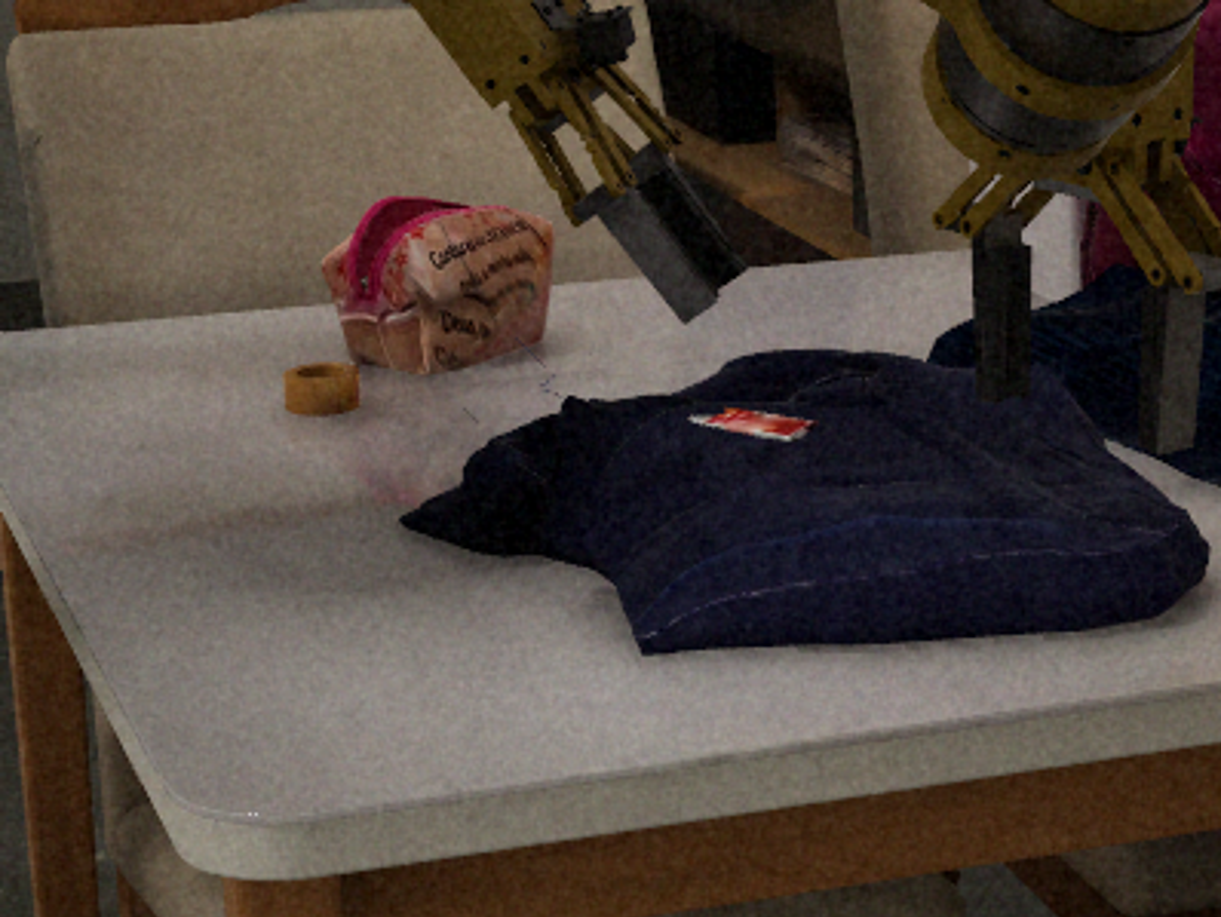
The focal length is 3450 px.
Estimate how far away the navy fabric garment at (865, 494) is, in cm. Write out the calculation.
Physical span: about 37.8 cm
Opposite edges: (399, 518), (1147, 481)
Apparent span = sqrt((1147 - 399)^2 + (518 - 481)^2) = 749 px
Distance = focal length * physical span / apparent span = 3450 * 37.8 / 749 = 174.1 cm
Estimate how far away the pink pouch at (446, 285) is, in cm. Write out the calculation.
Physical span: about 13.5 cm
Opposite edges: (329, 285), (551, 285)
Apparent span = 551 - 329 = 222 px
Distance = focal length * physical span / apparent span = 3450 * 13.5 / 222 = 209.8 cm
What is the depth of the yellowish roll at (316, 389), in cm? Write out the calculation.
Physical span: about 4.4 cm
Opposite edges: (282, 389), (361, 389)
Apparent span = 361 - 282 = 79 px
Distance = focal length * physical span / apparent span = 3450 * 4.4 / 79 = 192.2 cm
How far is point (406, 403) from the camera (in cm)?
199.0
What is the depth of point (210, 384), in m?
2.03
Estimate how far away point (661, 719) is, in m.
1.48
